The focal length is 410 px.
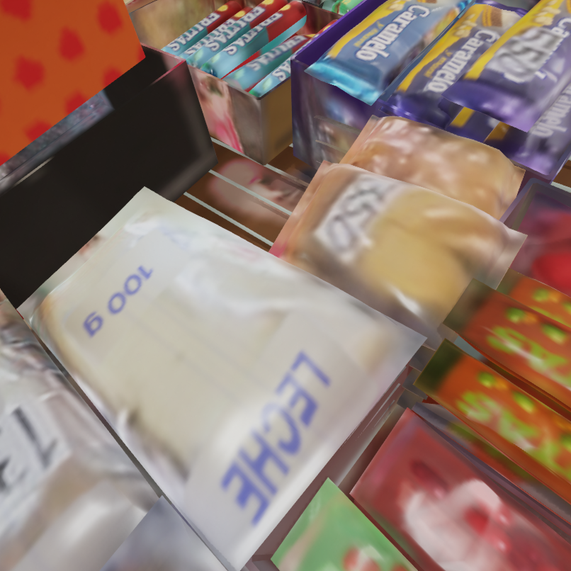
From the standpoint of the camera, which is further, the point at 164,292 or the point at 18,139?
the point at 18,139

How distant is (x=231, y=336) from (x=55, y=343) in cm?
6.1

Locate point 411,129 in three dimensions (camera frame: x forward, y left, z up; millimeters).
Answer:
(189, -55, 69)

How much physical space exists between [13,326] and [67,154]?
0.340 ft

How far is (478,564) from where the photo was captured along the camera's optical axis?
10.9 cm

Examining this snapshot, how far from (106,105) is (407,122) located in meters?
0.280

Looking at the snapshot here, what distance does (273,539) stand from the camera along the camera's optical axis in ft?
0.383

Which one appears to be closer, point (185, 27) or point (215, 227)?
point (215, 227)

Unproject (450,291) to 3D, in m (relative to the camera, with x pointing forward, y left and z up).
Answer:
(0.126, -0.049, -0.002)

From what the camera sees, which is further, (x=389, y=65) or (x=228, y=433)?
(x=389, y=65)

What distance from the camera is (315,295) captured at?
0.411 feet

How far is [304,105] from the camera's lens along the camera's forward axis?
0.820 feet

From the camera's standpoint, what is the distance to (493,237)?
136 millimetres

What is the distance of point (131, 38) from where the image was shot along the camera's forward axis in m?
0.233

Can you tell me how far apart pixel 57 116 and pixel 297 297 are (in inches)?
7.17

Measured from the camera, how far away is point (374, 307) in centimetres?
12.9

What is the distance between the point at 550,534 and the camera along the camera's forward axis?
0.367 feet
